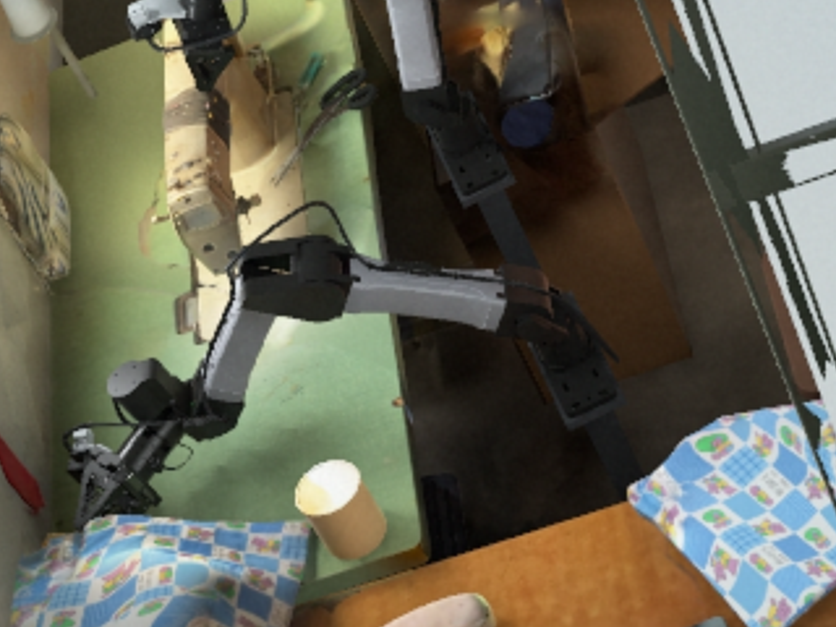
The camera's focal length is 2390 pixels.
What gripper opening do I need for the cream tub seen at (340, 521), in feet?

0.3 feet

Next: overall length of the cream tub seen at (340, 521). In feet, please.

0.4 feet

